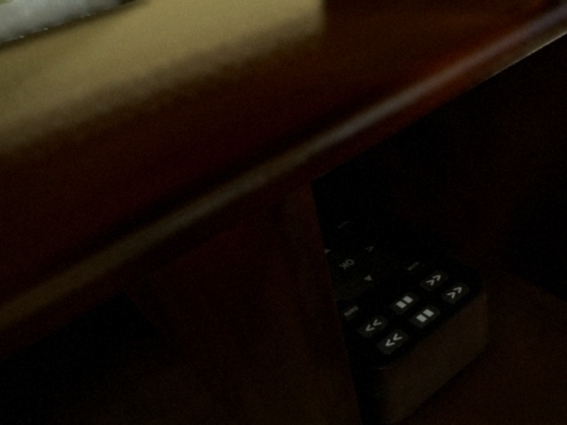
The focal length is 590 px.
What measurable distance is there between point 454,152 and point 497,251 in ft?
0.142

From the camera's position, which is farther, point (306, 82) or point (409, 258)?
point (409, 258)

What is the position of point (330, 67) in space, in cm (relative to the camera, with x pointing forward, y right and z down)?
(9.7, 0.8, -2.4)

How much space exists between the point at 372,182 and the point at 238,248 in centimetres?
18.3

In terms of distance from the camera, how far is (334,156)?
0.081 m

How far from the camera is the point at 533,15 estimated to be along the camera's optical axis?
0.098 m

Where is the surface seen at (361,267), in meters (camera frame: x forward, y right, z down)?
(0.208, 0.028, 0.019)

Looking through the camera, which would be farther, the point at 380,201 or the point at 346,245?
the point at 380,201

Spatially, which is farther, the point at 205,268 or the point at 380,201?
the point at 380,201

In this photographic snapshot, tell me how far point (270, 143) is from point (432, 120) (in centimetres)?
15.9

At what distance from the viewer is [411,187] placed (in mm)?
255

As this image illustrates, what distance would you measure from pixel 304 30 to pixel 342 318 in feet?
0.343

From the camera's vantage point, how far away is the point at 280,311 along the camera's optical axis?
103 mm

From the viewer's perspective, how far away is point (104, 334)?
0.251 meters

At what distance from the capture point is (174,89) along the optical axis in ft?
0.337

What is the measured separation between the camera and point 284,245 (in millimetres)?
87

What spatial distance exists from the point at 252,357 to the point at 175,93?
65 millimetres

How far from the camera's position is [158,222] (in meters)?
0.070

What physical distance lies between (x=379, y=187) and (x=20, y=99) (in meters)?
0.188

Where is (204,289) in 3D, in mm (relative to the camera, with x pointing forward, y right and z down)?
(142, -19, 19)

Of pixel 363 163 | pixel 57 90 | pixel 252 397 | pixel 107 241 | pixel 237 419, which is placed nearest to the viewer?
pixel 107 241

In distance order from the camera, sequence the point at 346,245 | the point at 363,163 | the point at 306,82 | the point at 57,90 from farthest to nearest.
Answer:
the point at 363,163
the point at 346,245
the point at 57,90
the point at 306,82

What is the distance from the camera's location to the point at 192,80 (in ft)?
0.343
